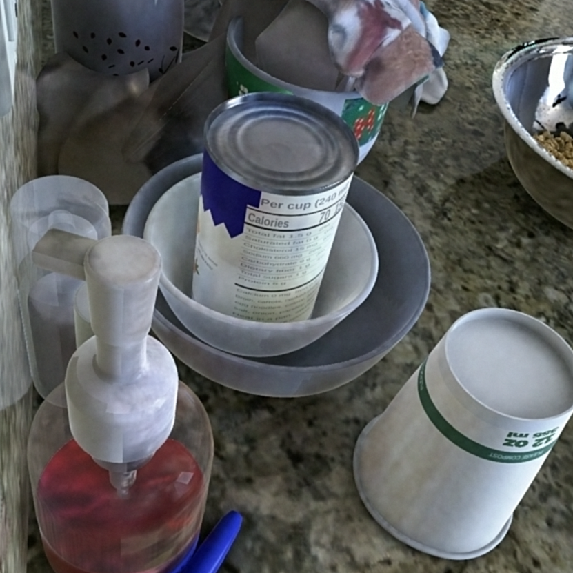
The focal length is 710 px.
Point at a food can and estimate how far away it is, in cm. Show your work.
Position in the image: (288, 214)
Edge pixels: (199, 201), (341, 213)
Size in the image = √((341 − 199)² + (213 − 201)²) = 143 px
Real size ≈ 7.0 cm
Distance from the camera = focal length × real size ÷ size in the image = 710 × 7.0 ÷ 143 = 34.8 cm
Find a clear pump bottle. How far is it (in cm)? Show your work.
Position in the image: (141, 525)
Edge pixels: (32, 492), (208, 489)
Size in the image = √((208 − 32)² + (492 − 489)²) = 176 px
Real size ≈ 6.6 cm
Distance from the camera = focal length × real size ÷ size in the image = 710 × 6.6 ÷ 176 = 26.6 cm
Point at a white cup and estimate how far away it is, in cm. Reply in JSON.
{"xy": [477, 458], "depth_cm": 30.4}
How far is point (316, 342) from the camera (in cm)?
43.0
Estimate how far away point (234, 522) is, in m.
0.34
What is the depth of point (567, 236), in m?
0.54
